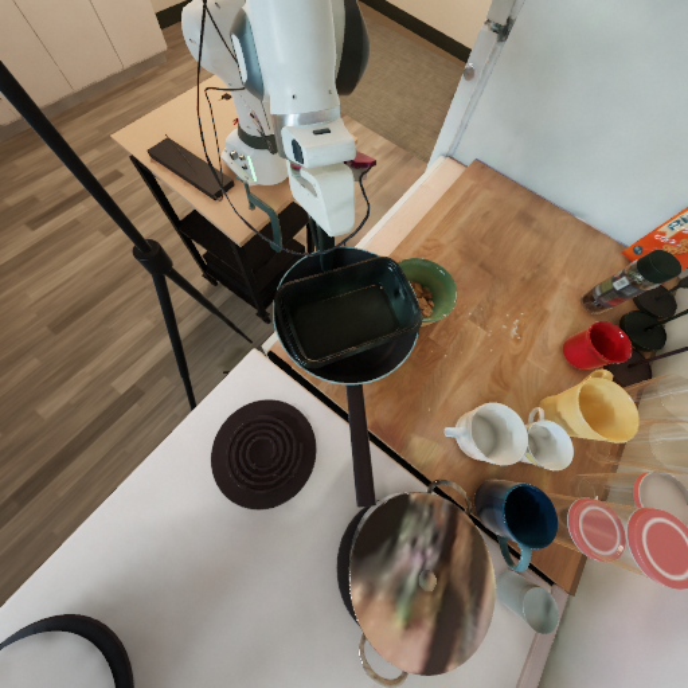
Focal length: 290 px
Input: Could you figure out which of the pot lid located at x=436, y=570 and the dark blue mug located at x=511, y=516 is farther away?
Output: The dark blue mug.
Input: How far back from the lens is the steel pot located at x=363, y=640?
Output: 391mm.
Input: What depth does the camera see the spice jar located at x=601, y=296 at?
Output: 658mm.
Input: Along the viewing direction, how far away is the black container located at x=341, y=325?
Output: 496mm.
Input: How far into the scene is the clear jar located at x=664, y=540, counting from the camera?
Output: 358mm.
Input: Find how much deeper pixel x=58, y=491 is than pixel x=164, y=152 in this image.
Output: 332mm.
